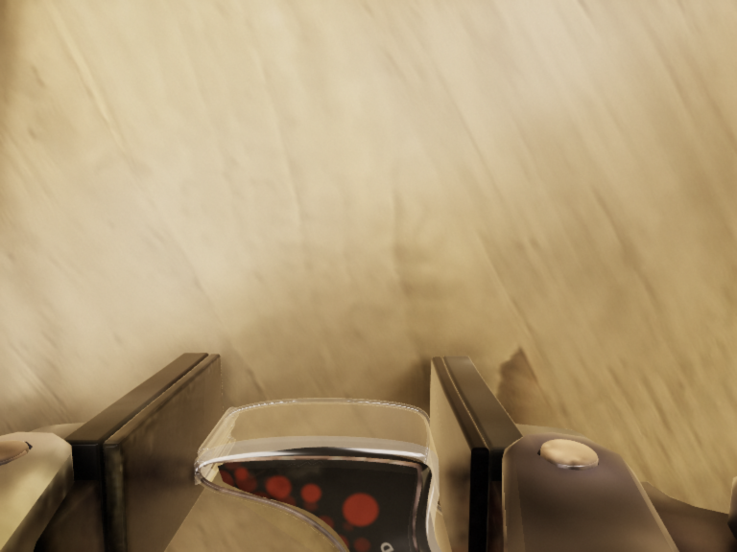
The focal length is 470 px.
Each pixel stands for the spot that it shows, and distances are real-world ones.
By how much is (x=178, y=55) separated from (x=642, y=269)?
0.095 meters

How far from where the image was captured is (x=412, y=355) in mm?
94

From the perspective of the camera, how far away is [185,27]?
8.6 cm

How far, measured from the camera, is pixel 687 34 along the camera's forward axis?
0.084 m

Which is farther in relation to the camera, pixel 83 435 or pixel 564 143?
pixel 564 143

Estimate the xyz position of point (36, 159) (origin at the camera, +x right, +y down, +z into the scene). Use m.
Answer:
(-0.063, -0.022, 0.090)

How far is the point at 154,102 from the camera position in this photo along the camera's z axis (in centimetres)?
8.8

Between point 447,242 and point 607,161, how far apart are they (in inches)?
1.29

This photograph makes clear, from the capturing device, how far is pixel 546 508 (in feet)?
0.121

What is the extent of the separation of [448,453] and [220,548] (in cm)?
6.5

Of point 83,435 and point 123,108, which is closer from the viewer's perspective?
point 83,435

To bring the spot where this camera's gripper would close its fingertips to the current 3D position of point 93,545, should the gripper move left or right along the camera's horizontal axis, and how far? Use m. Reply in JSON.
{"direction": "left", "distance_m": 0.021}

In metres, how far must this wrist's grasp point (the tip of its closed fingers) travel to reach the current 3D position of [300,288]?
0.023

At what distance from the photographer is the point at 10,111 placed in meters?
0.089

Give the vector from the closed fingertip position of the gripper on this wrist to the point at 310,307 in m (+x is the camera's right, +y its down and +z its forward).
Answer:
(-0.003, -0.019, 0.001)

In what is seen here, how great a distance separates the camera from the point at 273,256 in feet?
0.301

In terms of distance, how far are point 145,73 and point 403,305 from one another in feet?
0.212

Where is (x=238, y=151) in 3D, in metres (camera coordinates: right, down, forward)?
(-0.024, -0.023, 0.089)

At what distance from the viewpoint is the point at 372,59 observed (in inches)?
3.38

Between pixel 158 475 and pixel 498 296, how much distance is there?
0.212 ft

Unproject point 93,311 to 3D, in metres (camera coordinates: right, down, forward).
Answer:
(-0.055, 0.007, 0.094)

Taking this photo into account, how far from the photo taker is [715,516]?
4.6 centimetres

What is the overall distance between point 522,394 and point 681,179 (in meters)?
0.050
